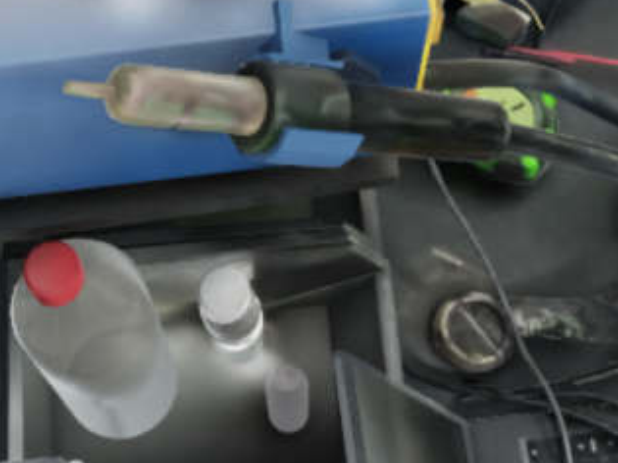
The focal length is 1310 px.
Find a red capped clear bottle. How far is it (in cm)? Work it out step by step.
Pixel: (112, 399)
Endpoints: (47, 380), (152, 300)
Size in pixels = √((152 - 47)² + (380 - 300)²) = 132 px
Actual size ≈ 7.5 cm
Distance = focal length · actual size / size in pixels = 1310 · 7.5 / 132 = 74.4 cm
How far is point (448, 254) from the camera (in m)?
0.901
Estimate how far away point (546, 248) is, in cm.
89.7
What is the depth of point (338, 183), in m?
0.671
